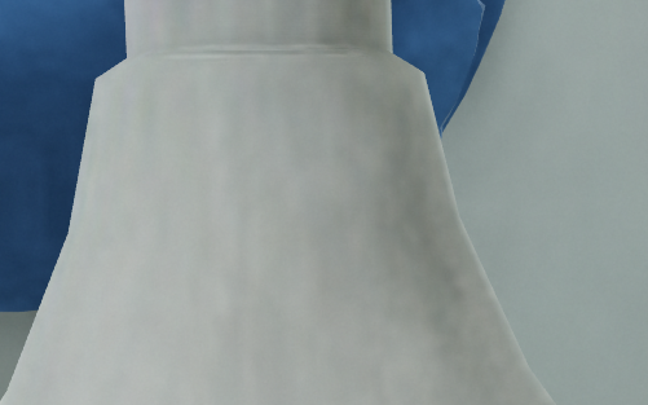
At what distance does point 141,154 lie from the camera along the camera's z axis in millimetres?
71

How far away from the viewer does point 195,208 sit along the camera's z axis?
6.8cm

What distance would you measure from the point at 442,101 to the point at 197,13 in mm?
88

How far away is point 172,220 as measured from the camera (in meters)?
0.07

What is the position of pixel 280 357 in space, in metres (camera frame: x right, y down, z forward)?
(-0.003, 0.011, 0.063)

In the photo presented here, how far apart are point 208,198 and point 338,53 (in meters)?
0.02

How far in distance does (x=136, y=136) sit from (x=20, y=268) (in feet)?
0.28

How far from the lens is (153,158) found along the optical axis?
0.07m

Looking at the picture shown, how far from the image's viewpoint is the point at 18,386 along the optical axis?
2.91 inches

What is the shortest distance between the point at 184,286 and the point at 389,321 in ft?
0.05

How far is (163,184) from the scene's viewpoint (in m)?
0.07

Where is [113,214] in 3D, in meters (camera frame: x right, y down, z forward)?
(-0.017, 0.001, 0.071)

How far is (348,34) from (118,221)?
2.5 cm

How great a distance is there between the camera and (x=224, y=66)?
2.73 inches

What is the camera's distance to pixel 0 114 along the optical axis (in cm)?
13.4

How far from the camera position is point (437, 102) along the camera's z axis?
6.07 inches

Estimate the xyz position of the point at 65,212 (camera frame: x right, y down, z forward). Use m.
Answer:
(-0.043, 0.002, 0.143)
